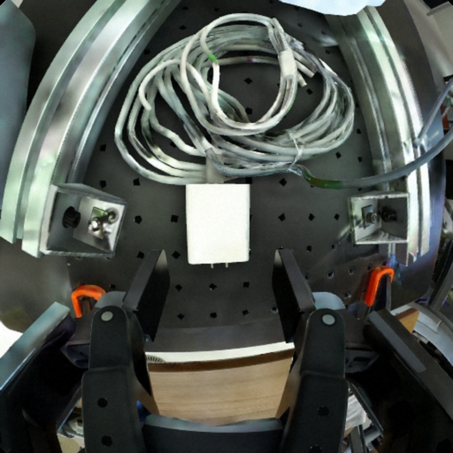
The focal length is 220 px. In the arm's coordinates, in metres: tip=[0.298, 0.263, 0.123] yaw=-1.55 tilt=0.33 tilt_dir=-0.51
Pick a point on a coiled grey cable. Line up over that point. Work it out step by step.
Coiled grey cable: at (315, 132)
Spot straight below the gripper: (214, 248)
Gap right in the picture ≈ 0.070 m
Gap up in the picture ≈ 0.077 m
Picture right, in the arm's axes = (cos(yaw), sin(yaw)) = (cos(-1.55), sin(-1.55)) = (0.021, -1.000)
Picture up, in the arm's axes = (-sin(yaw), cos(yaw)) = (1.000, 0.021)
Move = gap right × picture right + gap up × picture up = 0.070 × (0.021, -1.000) + 0.077 × (1.000, 0.021) = (0.078, -0.068) m
New position = tip + move = (0.298, 0.263) + (0.078, -0.068) = (0.376, 0.195) m
Distance to move = √(0.078² + (-0.068)²) = 0.103 m
Already lined up (within 0.02 m)? 0.103 ≥ 0.02, so no
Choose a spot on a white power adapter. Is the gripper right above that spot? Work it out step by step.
White power adapter: at (211, 215)
Spot straight below the gripper: (214, 248)
Gap right in the picture ≈ -0.002 m
Gap up in the picture ≈ 0.020 m
Picture right, in the arm's axes = (cos(yaw), sin(yaw)) = (cos(-1.55), sin(-1.55)) = (0.021, -1.000)
Picture up, in the arm's axes = (-sin(yaw), cos(yaw)) = (1.000, 0.021)
Move = gap right × picture right + gap up × picture up = -0.002 × (0.021, -1.000) + 0.020 × (1.000, 0.021) = (0.020, 0.002) m
New position = tip + move = (0.298, 0.263) + (0.020, 0.002) = (0.318, 0.265) m
Distance to move = √(0.020² + 0.002²) = 0.02010 m
Lined up (within 0.02 m)? 0.02010 ≥ 0.02, so no
